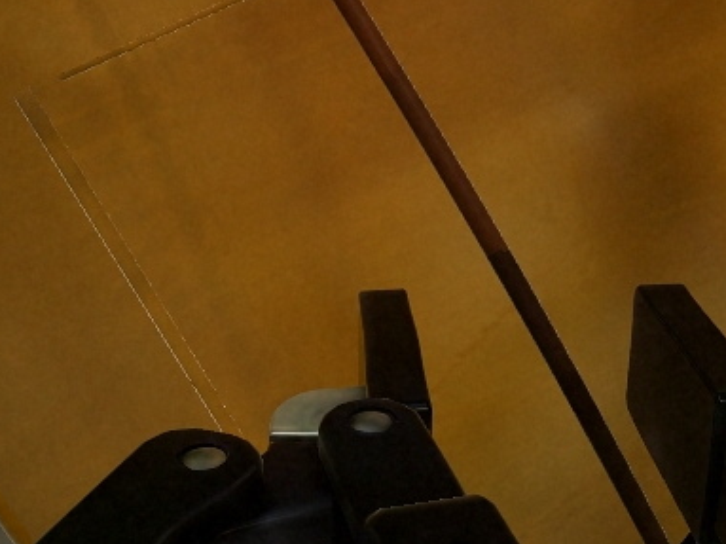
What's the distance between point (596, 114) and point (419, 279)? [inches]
2.9
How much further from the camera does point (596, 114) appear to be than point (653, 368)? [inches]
7.2
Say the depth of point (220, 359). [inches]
13.4
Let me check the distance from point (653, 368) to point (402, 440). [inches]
2.1
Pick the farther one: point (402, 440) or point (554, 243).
point (554, 243)
